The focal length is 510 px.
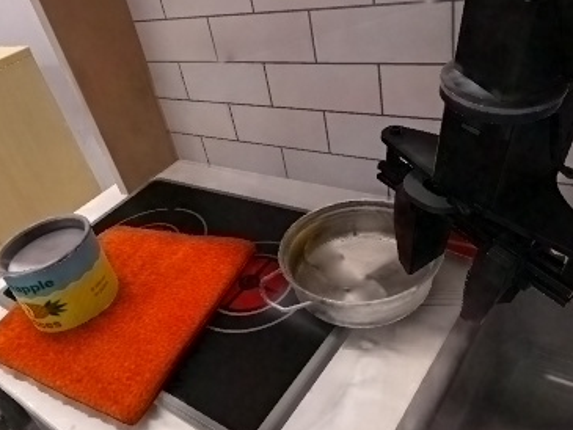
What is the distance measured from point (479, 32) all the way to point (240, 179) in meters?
0.34

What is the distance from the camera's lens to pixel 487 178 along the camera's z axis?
188 mm

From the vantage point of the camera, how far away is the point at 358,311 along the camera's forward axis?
0.28 metres

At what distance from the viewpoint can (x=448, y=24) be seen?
1.048 ft

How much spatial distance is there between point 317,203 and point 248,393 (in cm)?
19.3

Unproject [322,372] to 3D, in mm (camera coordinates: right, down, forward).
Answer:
(19, 89, 284)

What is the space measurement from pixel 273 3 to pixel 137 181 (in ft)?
0.74

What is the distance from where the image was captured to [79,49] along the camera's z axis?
433mm

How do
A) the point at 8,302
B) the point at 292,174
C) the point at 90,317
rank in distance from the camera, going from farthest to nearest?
the point at 292,174 > the point at 8,302 > the point at 90,317

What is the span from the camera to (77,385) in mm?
287

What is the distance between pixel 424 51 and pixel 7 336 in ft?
1.11

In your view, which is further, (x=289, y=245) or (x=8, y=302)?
(x=8, y=302)

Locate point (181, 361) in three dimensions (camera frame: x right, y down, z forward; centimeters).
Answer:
(-6.4, 8.8, 29.4)

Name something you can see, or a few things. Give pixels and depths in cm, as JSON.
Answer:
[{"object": "orange cloth", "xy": [170, 300], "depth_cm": 33.0}, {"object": "silver metal pot", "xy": [333, 239], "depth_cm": 36.2}, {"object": "pineapple can", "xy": [74, 298], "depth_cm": 31.5}]

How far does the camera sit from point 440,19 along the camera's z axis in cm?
32.1

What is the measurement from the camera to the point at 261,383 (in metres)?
0.28

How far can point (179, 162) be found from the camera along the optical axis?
0.54m
